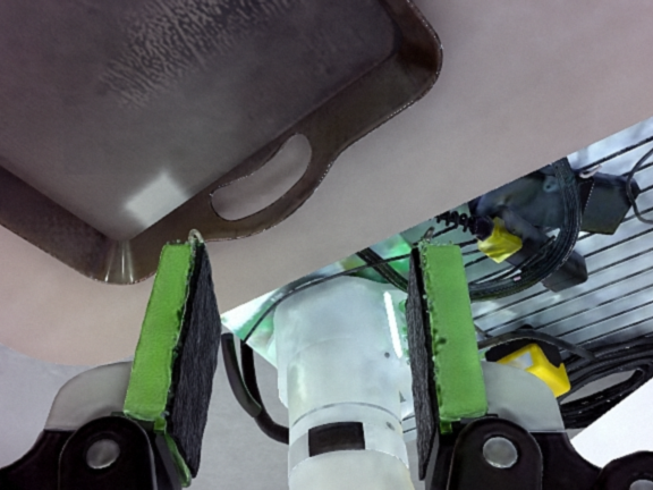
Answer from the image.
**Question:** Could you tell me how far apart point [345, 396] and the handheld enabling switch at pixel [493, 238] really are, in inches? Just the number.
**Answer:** 7.8

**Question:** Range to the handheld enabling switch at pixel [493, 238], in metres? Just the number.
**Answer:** 0.637

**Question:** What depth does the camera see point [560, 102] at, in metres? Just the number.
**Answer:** 0.428

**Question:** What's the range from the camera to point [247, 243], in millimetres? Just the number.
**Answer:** 506

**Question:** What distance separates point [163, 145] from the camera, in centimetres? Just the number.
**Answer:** 43.7

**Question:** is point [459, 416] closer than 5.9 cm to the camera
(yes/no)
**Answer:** no

